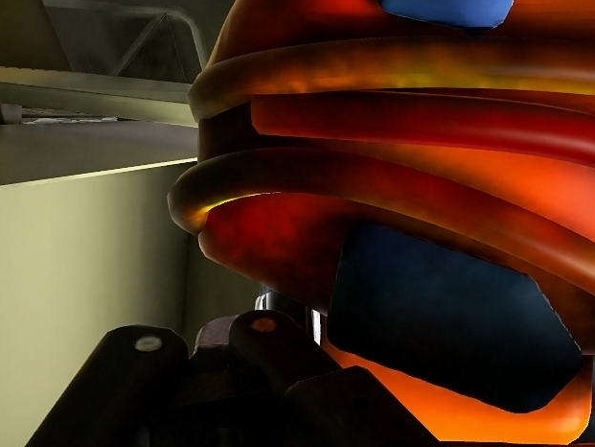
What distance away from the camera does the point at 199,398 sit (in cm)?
10.4

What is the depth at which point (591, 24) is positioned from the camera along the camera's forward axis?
0.307ft

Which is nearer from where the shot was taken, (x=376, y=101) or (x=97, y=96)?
(x=376, y=101)

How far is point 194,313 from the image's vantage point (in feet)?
2.741

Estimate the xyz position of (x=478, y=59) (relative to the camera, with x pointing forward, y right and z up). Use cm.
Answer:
(8.6, 2.2, 2.0)

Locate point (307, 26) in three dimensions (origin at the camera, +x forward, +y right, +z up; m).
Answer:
(0.095, 0.001, 0.026)

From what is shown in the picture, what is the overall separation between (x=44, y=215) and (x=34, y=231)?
1.7cm

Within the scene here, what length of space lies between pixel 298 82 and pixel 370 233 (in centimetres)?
2.4

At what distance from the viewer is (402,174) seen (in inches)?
3.66

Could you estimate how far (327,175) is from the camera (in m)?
0.094

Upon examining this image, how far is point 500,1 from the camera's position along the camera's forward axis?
0.285ft

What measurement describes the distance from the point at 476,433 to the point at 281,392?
5.2 centimetres

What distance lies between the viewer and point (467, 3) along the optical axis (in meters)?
0.087

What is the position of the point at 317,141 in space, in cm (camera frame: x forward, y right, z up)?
(10.1, 0.3, 1.1)

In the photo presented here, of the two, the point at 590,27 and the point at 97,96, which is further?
the point at 97,96

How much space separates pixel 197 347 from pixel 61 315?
534mm

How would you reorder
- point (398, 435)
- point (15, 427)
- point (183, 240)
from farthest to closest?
point (183, 240) > point (15, 427) > point (398, 435)

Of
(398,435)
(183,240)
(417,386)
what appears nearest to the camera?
(398,435)

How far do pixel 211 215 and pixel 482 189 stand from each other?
4.4 cm

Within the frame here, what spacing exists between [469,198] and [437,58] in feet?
0.059

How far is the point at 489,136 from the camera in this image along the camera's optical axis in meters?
0.089

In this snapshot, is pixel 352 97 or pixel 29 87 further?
pixel 29 87

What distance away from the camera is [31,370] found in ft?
1.941
